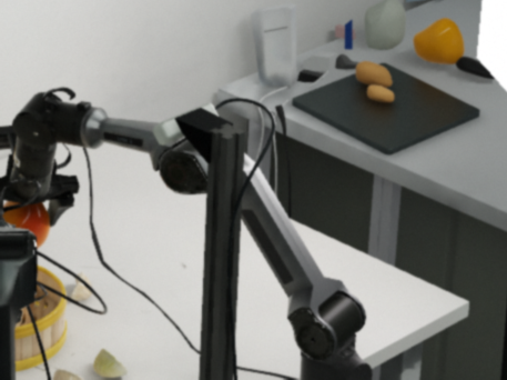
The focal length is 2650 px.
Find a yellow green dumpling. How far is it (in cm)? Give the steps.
Location: (108, 368)
Edges: (96, 355), (117, 376)
Span in pixels = sqrt((117 - 96)^2 + (376 - 355)^2) = 30 px
Real span ≈ 4.3 cm
Depth = focal length * real span / span in pixels = 2650 * 4.3 / 30 = 379.8 cm
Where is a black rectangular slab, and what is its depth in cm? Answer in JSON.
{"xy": [341, 98], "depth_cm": 453.5}
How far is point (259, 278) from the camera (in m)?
3.922
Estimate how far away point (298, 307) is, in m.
3.515
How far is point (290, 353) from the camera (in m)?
3.731
